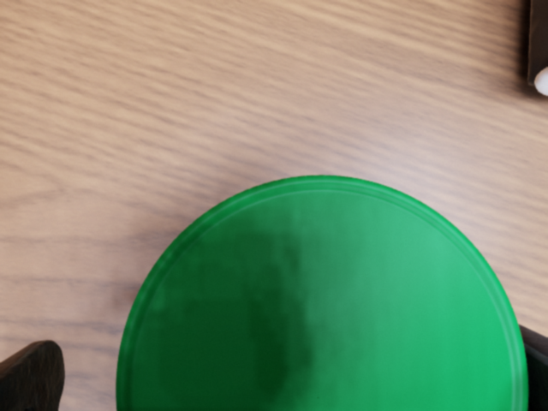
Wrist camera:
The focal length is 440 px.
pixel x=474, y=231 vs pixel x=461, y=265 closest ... pixel x=461, y=265
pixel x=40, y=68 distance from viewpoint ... 15.9 cm
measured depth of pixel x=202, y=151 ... 15.8 cm
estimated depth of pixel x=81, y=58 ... 16.0 cm
